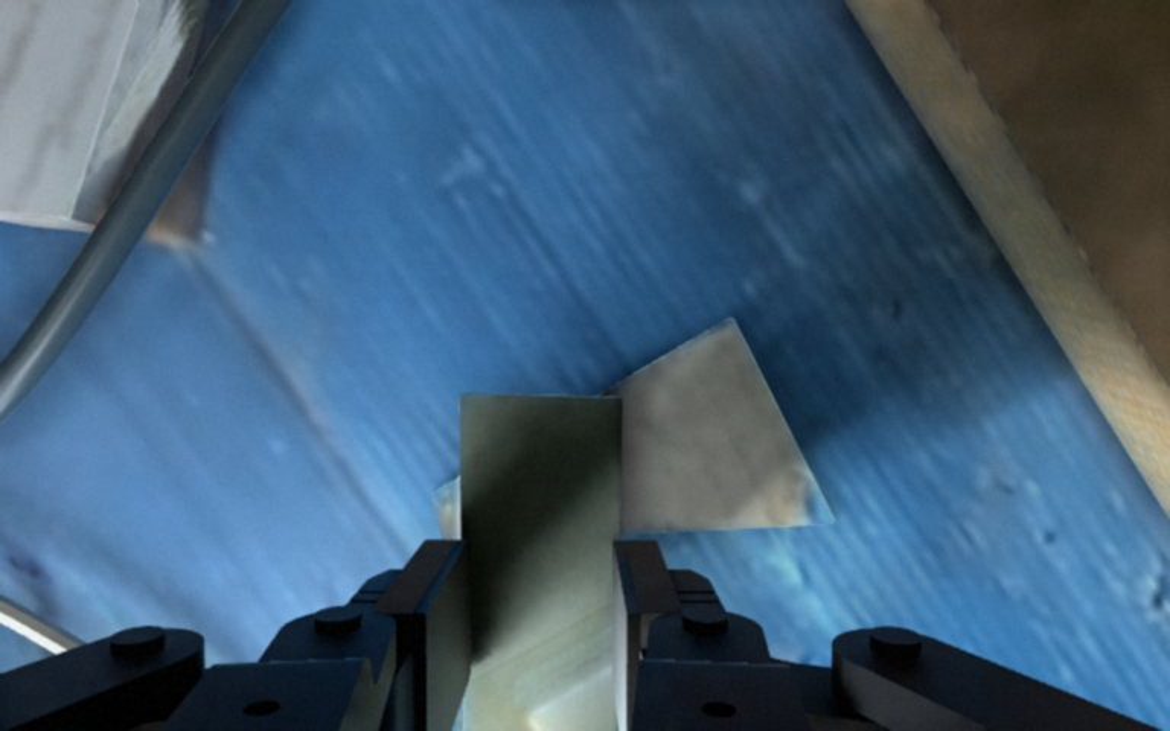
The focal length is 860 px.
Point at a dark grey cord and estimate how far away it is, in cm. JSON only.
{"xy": [79, 303], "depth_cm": 13.7}
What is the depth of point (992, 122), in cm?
13.7
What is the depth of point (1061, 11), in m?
0.134
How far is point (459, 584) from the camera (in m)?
0.123
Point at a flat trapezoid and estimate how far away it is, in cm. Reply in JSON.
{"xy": [741, 442], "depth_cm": 16.0}
